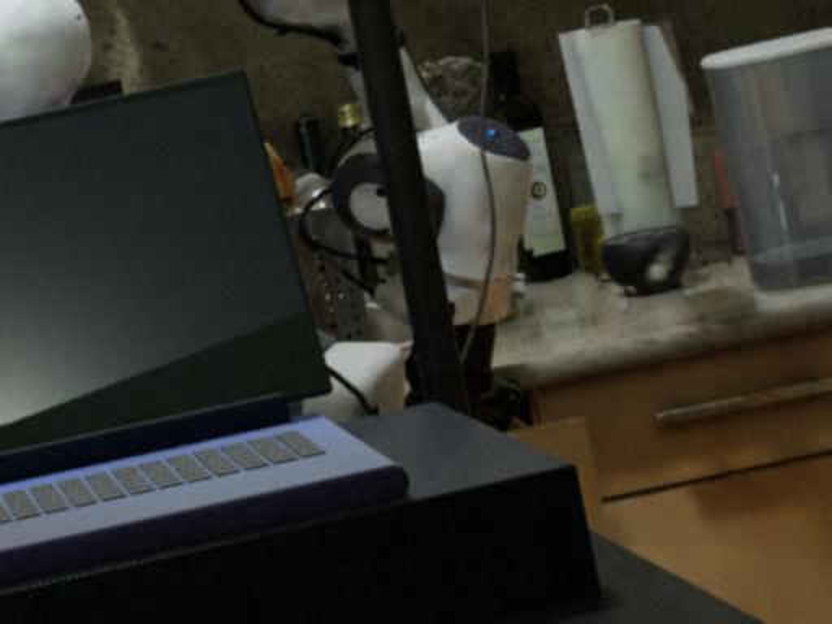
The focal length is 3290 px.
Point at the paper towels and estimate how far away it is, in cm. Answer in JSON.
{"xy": [618, 77], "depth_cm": 358.1}
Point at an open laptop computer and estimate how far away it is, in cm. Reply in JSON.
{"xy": [72, 392], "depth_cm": 229.5}
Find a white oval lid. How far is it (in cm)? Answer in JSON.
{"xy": [797, 43], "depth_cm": 334.5}
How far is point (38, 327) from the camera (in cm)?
231.1
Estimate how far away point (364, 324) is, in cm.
337.4
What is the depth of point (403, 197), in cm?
244.2
